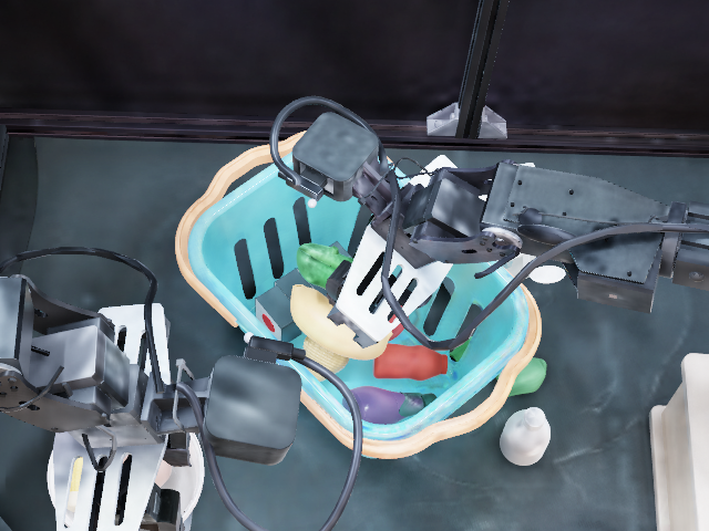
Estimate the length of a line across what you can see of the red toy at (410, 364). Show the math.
True span ~ 2.7 cm
Endpoints: (410, 379), (411, 346)
Apparent span = sqrt((411 - 410)**2 + (379 - 346)**2) = 33 px
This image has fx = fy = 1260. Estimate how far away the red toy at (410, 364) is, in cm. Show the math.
Distance from the camera = focal length * true span / apparent span = 1260 * 2.7 / 33 = 103.1 cm
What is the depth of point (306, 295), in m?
1.01
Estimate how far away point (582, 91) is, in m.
1.14
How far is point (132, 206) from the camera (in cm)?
112.7
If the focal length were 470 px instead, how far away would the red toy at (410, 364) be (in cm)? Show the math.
Distance from the camera = focal length * true span / apparent span = 470 * 2.7 / 33 = 38.5 cm
